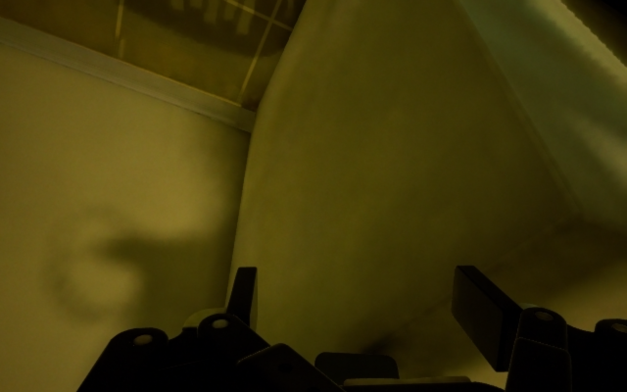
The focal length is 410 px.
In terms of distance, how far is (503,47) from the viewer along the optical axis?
0.909 feet

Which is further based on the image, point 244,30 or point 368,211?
point 244,30

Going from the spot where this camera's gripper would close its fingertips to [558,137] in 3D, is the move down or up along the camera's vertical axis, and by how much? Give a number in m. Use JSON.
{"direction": "up", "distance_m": 0.064}

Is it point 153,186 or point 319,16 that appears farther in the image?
point 153,186

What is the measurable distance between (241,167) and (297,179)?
0.455 metres

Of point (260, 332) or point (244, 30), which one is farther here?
point (244, 30)

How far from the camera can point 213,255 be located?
802 mm

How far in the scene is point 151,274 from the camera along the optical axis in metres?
0.723

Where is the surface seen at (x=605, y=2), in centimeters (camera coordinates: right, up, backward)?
(64.9, 42.9, -90.2)

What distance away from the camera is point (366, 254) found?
0.320m

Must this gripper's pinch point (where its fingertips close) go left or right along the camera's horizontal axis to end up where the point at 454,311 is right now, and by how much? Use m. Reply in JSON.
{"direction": "right", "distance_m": 0.039}

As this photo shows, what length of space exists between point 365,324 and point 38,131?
794mm

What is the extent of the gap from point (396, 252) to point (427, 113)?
10.4 centimetres

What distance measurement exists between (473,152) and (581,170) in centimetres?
5.7

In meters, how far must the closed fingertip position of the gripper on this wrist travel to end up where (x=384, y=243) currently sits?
0.138

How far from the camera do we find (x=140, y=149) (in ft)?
2.886

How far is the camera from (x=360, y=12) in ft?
1.693

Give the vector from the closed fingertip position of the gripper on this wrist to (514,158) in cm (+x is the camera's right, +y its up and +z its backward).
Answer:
(8.7, 5.3, -4.1)

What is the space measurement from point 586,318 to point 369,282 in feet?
0.444

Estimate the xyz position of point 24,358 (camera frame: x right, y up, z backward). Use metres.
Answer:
(-0.404, -0.227, -0.570)

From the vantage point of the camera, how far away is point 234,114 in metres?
1.069

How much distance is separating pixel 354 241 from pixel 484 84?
16.1cm

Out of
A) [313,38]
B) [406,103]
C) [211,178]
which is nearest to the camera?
[406,103]

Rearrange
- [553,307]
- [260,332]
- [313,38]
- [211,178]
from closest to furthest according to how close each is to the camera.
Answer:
1. [553,307]
2. [260,332]
3. [313,38]
4. [211,178]

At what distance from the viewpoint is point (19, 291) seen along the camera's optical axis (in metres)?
0.616

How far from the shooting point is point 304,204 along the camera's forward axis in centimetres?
49.8

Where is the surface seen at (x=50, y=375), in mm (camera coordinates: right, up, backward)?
(-369, -252, -571)
